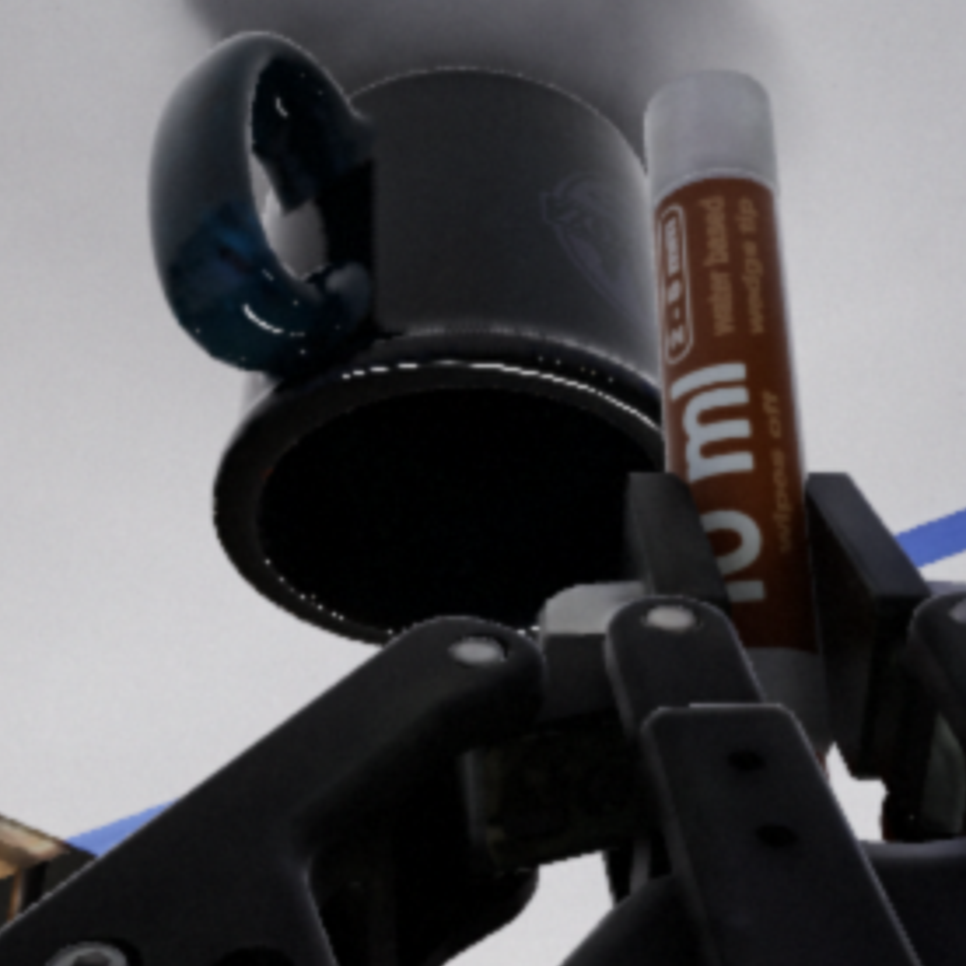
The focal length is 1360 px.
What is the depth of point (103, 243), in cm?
33.7
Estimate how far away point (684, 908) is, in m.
0.092
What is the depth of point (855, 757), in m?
0.144
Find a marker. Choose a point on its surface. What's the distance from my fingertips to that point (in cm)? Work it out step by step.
Where the fingertips would meet: pixel (730, 547), depth ≈ 17.3 cm
Marker: pixel (729, 376), depth ≈ 16.4 cm
Forward = object depth - fingertip depth = 16.4 - 17.3 = -0.9 cm
Right of the fingertips ≈ -0.1 cm
Down from the fingertips ≈ -2.0 cm
Distance = √(forward² + right² + down²) = √((-0.9)² + (-0.1)² + (-2.0)²) = 2.2 cm
